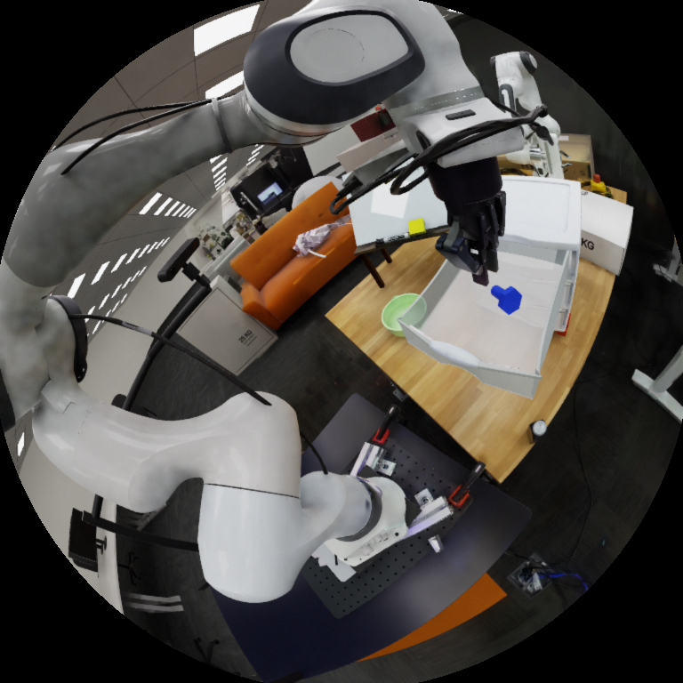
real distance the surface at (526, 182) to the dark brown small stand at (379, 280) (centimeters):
65
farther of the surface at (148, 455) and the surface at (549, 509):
surface at (549, 509)
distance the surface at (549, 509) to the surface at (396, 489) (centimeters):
95
